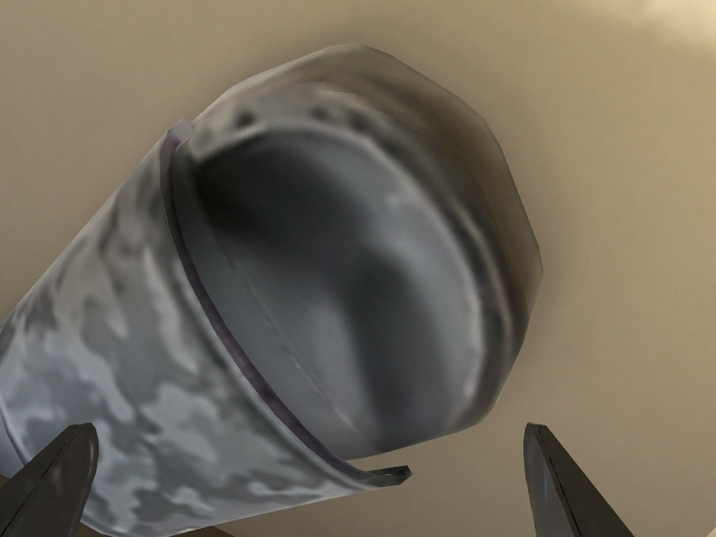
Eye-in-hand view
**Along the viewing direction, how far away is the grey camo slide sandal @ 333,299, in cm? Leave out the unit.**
19.2

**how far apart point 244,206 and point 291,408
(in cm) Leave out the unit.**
7.3

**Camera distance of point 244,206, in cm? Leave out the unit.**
18.3

